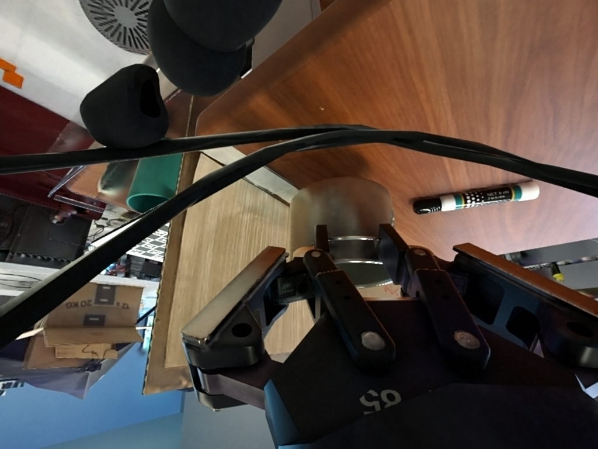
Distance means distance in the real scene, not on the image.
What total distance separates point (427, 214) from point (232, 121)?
0.276 meters

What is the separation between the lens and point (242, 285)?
97mm

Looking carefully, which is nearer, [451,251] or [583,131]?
[583,131]

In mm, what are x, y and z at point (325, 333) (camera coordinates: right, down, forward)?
(9, 35, 84)

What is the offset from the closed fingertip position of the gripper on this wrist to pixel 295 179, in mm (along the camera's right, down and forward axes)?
(-38, -52, 81)

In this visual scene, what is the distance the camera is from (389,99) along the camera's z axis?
172 millimetres

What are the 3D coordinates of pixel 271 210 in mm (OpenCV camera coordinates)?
(-29, -15, 275)

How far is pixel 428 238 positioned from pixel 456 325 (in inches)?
15.42

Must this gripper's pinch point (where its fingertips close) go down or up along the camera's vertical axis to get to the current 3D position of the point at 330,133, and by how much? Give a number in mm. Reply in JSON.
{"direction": "up", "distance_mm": 32}

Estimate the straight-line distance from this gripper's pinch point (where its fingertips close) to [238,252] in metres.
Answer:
0.103

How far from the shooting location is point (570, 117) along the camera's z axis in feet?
0.635

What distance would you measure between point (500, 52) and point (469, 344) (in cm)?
16.4

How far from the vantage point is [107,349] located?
115.4 cm

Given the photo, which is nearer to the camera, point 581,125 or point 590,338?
point 590,338

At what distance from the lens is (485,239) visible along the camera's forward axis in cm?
44.9

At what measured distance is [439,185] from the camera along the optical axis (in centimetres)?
27.5

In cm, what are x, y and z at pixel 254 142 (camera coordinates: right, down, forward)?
(-1.3, -2.4, 7.5)

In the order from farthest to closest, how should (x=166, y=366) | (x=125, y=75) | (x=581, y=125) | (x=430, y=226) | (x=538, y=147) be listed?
(x=430, y=226) > (x=538, y=147) > (x=581, y=125) > (x=166, y=366) > (x=125, y=75)

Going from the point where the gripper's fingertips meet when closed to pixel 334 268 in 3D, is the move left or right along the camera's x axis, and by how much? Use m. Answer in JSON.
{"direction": "left", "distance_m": 0.019}

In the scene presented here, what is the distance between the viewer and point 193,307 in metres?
0.178

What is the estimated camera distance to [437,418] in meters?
0.037

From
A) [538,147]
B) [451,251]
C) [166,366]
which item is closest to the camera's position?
[166,366]

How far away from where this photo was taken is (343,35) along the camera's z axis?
0.440ft

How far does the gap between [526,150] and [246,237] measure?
0.848 feet

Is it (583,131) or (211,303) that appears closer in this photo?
(211,303)

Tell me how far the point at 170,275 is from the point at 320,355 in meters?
0.133

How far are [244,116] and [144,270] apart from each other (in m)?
1.766
